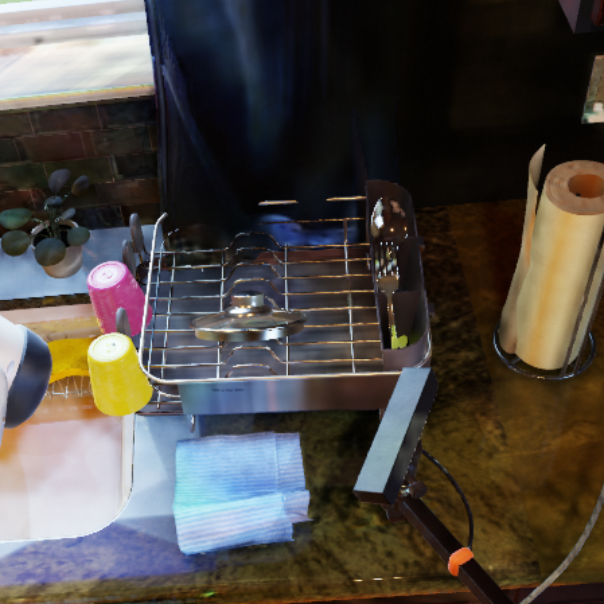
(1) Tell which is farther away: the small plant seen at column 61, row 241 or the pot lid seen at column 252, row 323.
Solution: the small plant
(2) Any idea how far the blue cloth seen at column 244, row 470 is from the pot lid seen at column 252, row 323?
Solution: 0.18 m
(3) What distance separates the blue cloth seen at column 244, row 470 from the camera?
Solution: 1.22 m
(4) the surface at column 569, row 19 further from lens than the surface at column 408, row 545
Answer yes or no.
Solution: no
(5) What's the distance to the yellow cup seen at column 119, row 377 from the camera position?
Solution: 1.18 m
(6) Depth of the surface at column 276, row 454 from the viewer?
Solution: 1.24 m
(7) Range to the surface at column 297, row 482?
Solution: 1.21 m
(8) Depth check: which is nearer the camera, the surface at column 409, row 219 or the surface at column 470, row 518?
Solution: the surface at column 470, row 518
